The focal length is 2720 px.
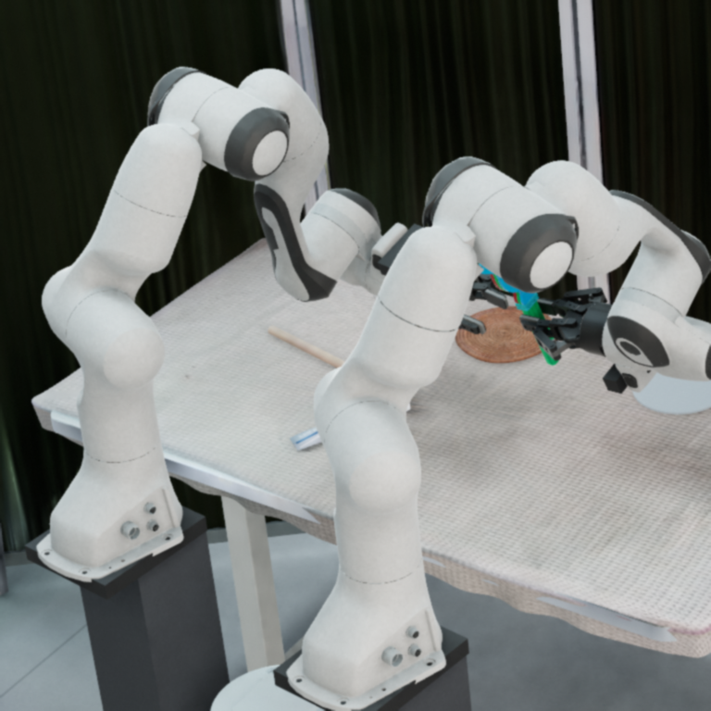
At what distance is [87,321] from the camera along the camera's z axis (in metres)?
3.731

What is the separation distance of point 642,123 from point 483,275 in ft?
1.359

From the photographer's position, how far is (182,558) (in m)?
3.969

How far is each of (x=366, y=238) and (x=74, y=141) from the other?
0.803 metres

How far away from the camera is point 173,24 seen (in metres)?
4.589

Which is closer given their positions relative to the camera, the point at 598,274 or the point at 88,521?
the point at 598,274

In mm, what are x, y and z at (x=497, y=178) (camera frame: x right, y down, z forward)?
(178, -222, 3406)

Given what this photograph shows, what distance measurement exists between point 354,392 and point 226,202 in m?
1.353

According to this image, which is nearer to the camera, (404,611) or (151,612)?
(404,611)

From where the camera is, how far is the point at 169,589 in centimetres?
396.7

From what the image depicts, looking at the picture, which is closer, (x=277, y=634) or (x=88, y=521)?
(x=88, y=521)

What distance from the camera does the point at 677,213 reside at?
4.338 metres

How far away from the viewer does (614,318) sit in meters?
3.702

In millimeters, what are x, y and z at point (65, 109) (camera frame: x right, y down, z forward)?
(-498, -422, 4667)

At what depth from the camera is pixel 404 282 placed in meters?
3.359

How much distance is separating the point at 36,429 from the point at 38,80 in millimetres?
699

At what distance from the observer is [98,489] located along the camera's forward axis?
3.868 meters

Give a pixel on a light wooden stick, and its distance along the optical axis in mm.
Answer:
[289,337], 4377 mm
